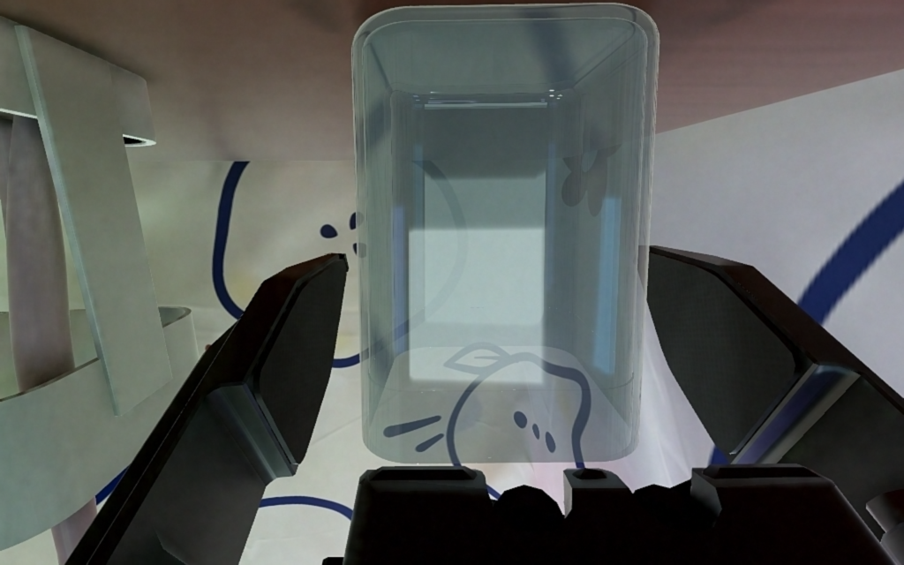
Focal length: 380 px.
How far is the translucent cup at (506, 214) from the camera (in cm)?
8.1
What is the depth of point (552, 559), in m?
0.024
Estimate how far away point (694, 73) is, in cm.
12.5
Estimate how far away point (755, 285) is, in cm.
7.0
